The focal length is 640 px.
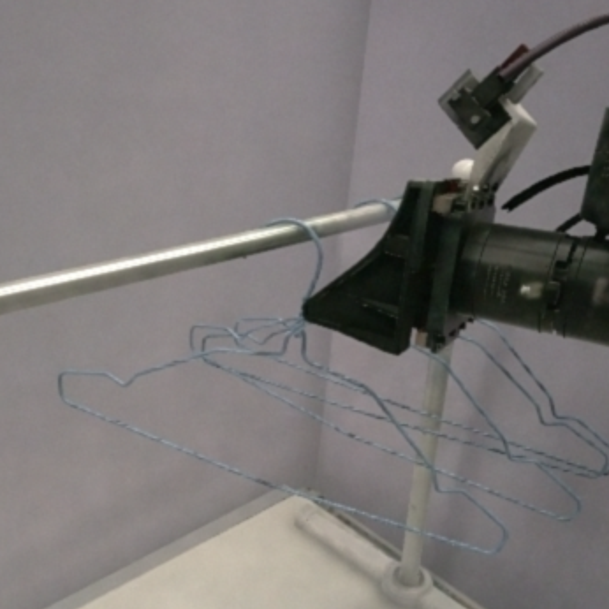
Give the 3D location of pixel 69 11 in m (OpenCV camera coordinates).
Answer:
(-0.203, -0.251, 0.560)

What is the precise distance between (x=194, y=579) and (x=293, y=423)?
27.1cm

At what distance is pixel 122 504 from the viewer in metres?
0.77

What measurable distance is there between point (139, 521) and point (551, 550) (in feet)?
1.67

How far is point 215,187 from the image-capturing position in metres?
0.72

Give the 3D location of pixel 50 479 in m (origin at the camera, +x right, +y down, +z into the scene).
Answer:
(-0.284, 0.195, 0.684)

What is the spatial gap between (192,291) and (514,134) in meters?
0.46

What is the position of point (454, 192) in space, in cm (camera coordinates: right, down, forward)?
(8.6, -6.3, 37.4)

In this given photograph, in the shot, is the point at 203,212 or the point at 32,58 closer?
the point at 32,58

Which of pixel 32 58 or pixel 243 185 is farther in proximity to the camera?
pixel 243 185

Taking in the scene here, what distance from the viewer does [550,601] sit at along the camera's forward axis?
0.76m

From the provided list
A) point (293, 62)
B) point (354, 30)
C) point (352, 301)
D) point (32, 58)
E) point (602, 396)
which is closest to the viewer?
point (352, 301)

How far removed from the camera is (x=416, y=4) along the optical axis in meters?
0.76

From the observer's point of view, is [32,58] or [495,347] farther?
[495,347]

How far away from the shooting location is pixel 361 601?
2.525ft

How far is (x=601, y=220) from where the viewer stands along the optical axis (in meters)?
0.32

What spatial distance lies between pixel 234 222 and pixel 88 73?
0.767 ft

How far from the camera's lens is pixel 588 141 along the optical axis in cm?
64.1

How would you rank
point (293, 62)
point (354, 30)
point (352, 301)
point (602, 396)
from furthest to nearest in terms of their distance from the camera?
point (354, 30), point (293, 62), point (602, 396), point (352, 301)

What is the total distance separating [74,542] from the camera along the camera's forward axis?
73.4 centimetres

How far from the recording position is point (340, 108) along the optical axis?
2.687 ft

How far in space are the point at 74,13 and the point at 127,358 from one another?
0.34m

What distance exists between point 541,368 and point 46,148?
1.827ft
